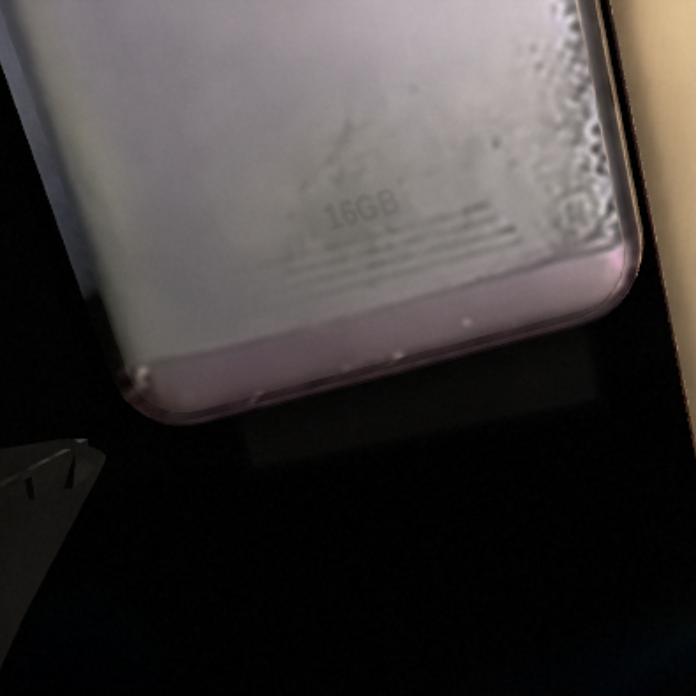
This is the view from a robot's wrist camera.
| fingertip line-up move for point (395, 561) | 0.004 m to the left and 0.039 m down |
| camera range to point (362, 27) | 0.145 m |
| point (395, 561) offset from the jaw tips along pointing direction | 0.035 m |
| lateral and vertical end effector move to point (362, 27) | 0.008 m to the left and 0.036 m up |
